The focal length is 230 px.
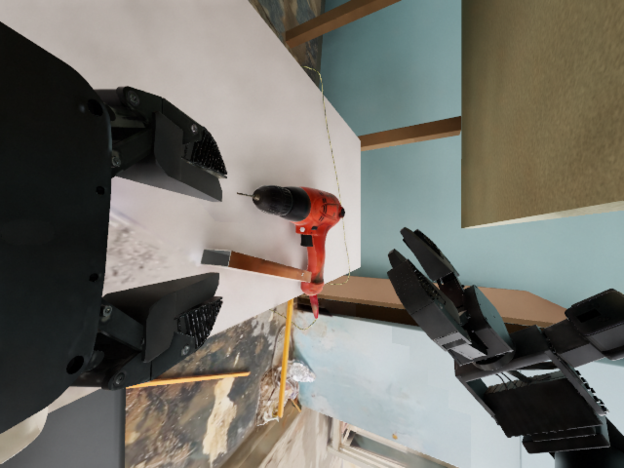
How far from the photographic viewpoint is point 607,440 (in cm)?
22.0

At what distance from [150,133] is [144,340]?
88 mm

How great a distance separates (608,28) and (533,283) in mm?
1269

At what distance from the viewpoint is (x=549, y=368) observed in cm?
25.2

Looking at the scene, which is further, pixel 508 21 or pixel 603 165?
pixel 508 21

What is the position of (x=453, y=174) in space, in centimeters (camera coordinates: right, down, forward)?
(77.3, -32.7, 127.3)

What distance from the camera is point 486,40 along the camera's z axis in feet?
1.673

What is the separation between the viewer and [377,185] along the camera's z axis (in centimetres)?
145.8

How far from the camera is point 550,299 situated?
40.37 inches

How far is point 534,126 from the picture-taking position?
0.262 metres

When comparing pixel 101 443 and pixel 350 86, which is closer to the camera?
pixel 101 443

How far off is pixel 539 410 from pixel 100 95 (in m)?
0.432

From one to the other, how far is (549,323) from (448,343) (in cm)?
122.6

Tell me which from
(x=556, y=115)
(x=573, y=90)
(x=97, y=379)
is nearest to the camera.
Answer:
(x=97, y=379)

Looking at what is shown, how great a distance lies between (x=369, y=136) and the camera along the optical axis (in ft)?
3.775

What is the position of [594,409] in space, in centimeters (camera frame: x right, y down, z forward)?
(27.8, 17.3, 23.0)

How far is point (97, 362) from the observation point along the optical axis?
0.084 m
